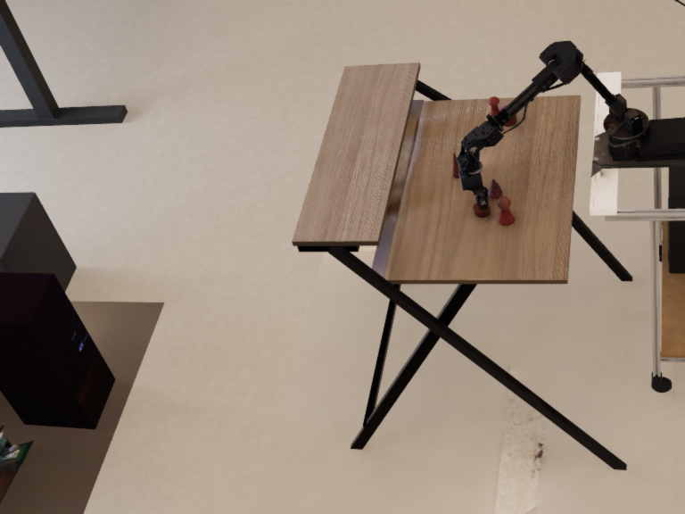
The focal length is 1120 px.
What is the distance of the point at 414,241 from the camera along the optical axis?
103.62 inches

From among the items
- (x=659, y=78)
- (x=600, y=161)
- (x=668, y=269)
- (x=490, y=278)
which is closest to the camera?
(x=490, y=278)

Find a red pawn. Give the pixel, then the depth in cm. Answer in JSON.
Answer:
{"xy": [505, 220], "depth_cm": 259.6}

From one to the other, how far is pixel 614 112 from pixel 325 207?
70.0 cm

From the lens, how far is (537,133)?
9.179 ft

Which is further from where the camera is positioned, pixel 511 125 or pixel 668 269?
pixel 668 269

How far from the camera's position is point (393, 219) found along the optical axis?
269.0 centimetres

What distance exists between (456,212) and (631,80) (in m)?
0.64

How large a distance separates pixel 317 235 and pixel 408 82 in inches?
21.46

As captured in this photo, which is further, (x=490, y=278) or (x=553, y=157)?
(x=553, y=157)

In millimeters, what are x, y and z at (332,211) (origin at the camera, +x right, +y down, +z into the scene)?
(-23, -105, 2574)

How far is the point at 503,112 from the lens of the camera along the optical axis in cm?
248.7

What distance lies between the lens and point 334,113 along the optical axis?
281.5cm

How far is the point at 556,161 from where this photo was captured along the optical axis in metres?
2.72

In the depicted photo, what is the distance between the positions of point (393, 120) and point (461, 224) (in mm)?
318

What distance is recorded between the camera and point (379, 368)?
3.16 metres

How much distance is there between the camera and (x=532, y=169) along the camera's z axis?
2.71 metres

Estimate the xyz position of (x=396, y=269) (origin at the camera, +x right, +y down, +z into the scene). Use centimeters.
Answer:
(12.4, 2.8, 258.3)
